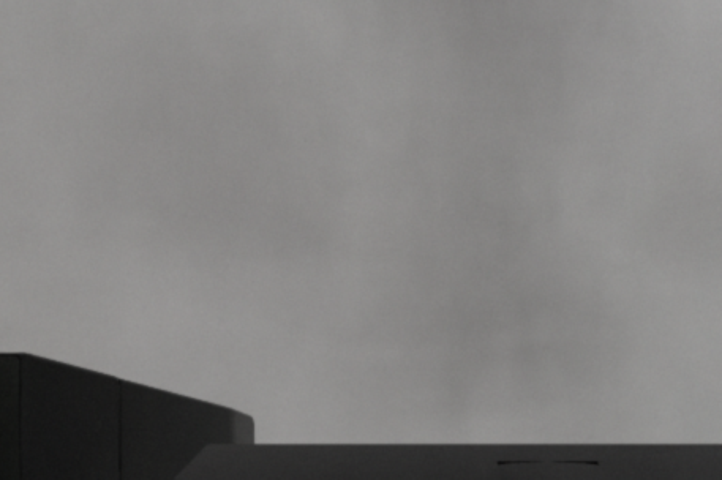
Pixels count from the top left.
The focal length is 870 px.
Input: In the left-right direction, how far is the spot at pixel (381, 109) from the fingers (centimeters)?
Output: left 2.9 centimeters
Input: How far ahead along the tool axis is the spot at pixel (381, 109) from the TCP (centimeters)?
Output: 10.1 centimeters
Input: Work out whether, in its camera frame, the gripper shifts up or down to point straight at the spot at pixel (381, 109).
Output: up
